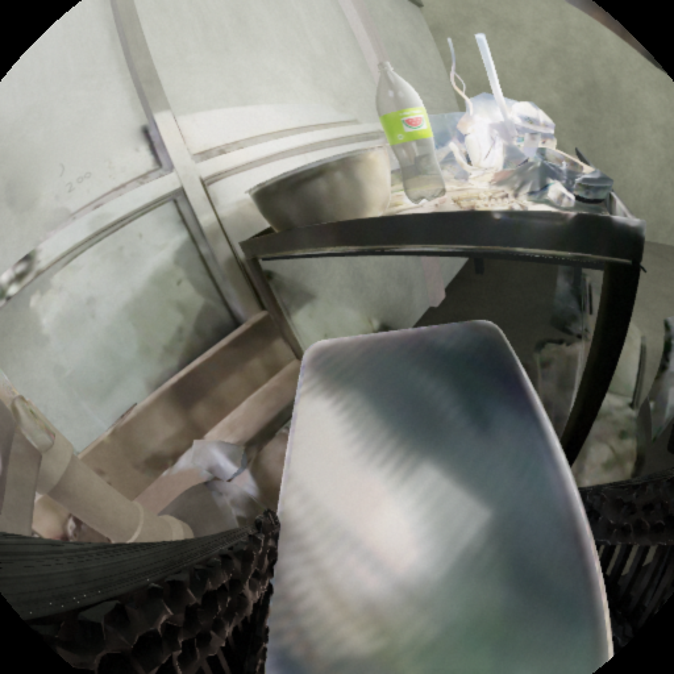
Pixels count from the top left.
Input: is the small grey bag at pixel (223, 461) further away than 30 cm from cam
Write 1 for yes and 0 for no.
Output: 1
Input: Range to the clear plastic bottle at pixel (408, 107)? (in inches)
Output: The camera is 13.8 in from the clear plastic bottle at pixel (408, 107).
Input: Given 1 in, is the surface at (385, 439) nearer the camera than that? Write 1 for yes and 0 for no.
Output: 0
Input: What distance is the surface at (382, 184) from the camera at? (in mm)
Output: Looks like 393 mm.
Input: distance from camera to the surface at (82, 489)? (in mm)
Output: I'd estimate 195 mm.
